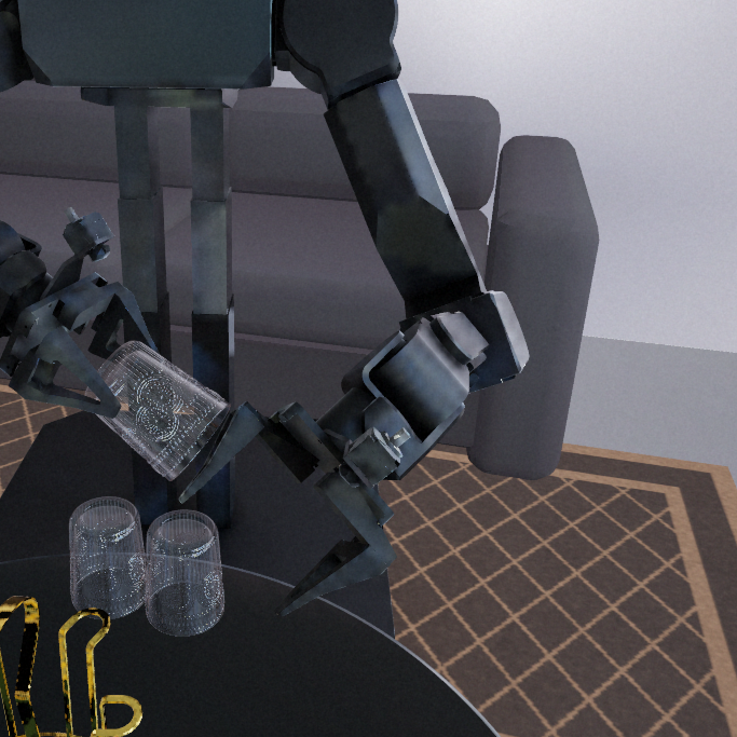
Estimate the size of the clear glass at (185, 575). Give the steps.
Real size ~ 11.8 cm
Edges: (185, 509), (185, 636)
Size in the image = 636 - 509 = 127 px
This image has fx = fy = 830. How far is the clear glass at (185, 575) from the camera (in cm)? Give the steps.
Distance = focal length * real size / size in the image = 830 * 11.8 / 127 = 77.1 cm
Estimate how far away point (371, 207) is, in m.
0.877
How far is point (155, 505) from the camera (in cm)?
125.5
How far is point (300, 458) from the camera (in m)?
0.607
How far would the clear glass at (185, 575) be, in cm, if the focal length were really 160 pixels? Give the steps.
Distance = focal length * real size / size in the image = 160 * 11.8 / 127 = 14.9 cm
